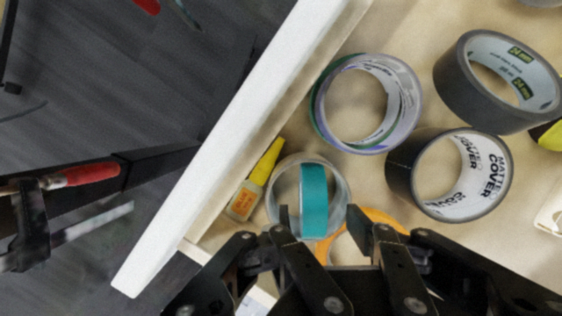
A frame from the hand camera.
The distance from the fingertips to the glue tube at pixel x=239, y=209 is 9.4 cm.
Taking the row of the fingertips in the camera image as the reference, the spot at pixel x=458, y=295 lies below it.
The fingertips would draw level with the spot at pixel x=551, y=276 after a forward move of 5.8 cm.
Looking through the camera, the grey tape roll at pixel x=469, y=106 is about 15.6 cm away.
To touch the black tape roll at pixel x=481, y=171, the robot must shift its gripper 16.7 cm to the right, 2.8 cm up and 3.6 cm forward.
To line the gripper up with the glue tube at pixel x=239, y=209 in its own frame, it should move 7.7 cm to the left and 1.8 cm down.
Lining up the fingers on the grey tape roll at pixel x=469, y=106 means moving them 11.8 cm to the right and 8.8 cm up.
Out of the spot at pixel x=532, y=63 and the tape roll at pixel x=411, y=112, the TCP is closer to the tape roll at pixel x=411, y=112.
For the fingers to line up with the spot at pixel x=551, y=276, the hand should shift 29.4 cm to the right.
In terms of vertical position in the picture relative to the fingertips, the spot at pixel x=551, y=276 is further down.
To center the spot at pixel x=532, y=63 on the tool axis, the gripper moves 19.0 cm to the right and 12.6 cm up.
